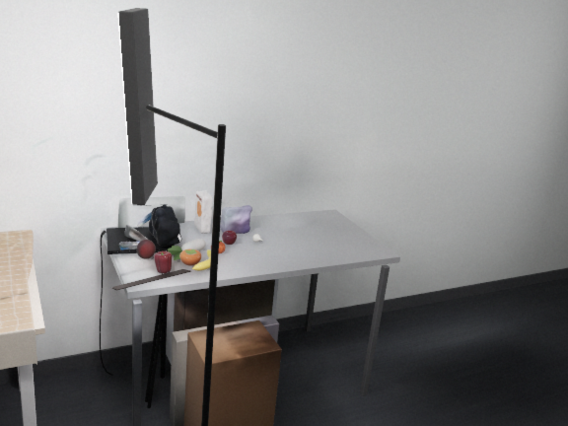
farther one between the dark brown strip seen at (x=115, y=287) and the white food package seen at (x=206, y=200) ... white food package
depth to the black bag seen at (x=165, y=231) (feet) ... 7.8
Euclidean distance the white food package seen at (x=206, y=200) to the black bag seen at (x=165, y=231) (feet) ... 0.9
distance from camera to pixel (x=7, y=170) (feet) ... 7.8
